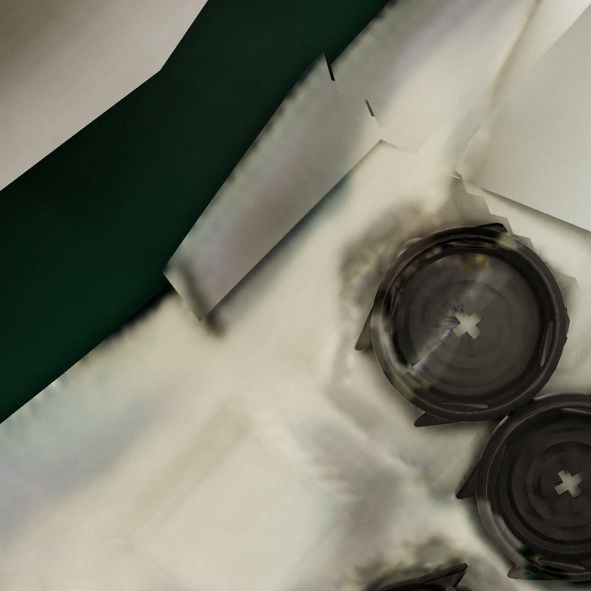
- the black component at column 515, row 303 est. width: 4.6 cm
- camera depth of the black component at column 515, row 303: 22.8 cm
